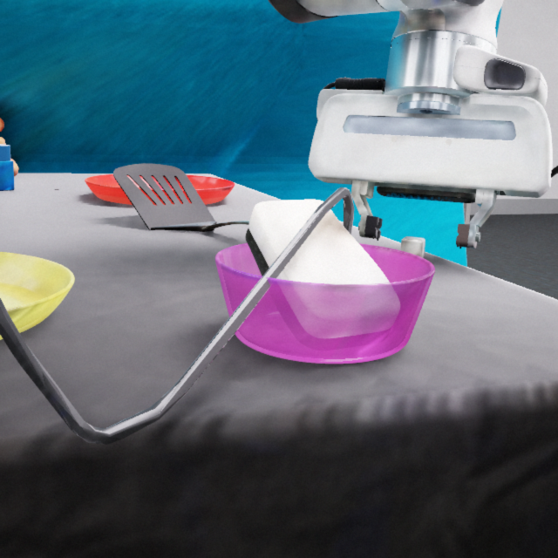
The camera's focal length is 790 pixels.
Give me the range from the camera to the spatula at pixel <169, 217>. 786mm
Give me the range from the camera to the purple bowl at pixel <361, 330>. 383mm
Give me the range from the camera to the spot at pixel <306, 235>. 414mm
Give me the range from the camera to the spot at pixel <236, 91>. 1302mm
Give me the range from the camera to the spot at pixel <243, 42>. 1268mm
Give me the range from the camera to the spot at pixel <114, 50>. 1205mm
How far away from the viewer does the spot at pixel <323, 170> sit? 683mm
